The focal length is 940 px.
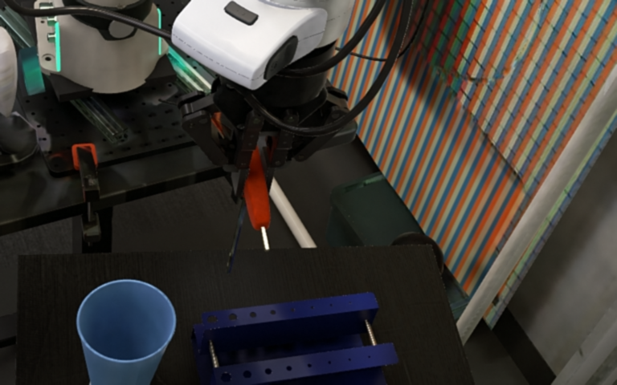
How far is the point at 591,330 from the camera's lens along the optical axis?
197.3 centimetres

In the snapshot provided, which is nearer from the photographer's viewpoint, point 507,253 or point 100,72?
point 100,72

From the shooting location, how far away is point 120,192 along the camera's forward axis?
4.117 feet

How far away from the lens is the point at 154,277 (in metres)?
1.07

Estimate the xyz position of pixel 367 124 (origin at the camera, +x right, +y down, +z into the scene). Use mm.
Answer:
(149, -171, 2356)

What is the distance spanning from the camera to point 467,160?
2008 mm

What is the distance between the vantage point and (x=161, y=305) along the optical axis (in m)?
0.91

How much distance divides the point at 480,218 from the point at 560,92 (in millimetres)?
404

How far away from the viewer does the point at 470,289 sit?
6.976 feet

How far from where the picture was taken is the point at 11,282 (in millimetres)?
2134

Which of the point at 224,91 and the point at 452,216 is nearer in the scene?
the point at 224,91

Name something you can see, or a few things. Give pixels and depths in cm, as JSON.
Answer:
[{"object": "blue cup", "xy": [117, 338], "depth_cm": 95.5}]

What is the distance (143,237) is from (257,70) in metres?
1.78

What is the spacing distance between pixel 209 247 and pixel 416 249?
119.9 cm

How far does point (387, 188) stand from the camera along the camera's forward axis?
234.3cm

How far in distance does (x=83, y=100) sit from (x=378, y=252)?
0.47 metres

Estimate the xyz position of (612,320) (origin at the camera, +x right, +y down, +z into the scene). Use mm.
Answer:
(614, 259, 1890)

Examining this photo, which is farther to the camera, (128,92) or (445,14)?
(445,14)
